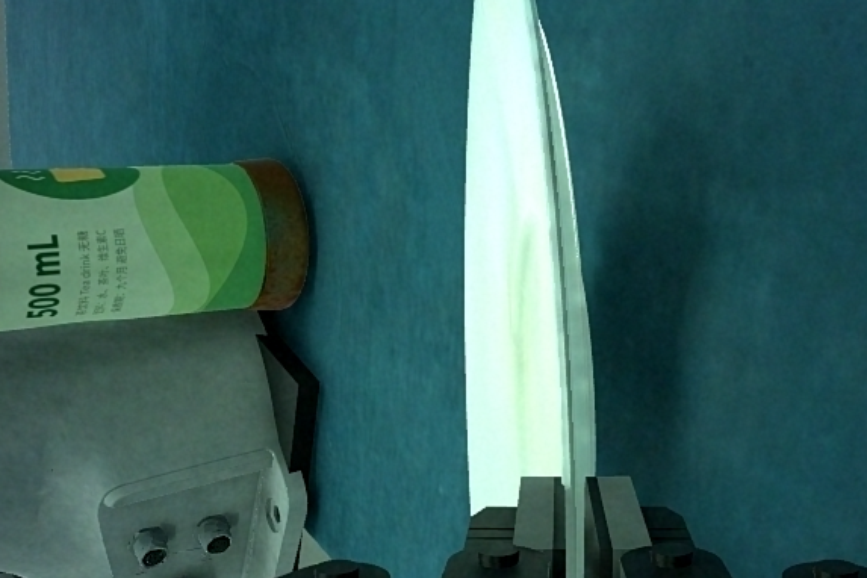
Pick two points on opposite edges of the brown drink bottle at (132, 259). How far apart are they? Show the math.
Physical size ≈ 6.3 cm
Edge pixels: (129, 166), (135, 317)
Apparent size = sqrt((135 - 129)^2 + (317 - 166)^2) = 151 px
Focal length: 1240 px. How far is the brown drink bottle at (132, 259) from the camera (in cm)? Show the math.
Distance = focal length * physical size / apparent size = 1240 * 6.3 / 151 = 51.7 cm
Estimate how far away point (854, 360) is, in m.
0.300
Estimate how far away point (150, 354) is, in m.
0.563
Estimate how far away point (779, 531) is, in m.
0.328
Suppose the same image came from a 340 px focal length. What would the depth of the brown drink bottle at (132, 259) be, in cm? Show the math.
Distance = focal length * physical size / apparent size = 340 * 6.3 / 151 = 14.2 cm
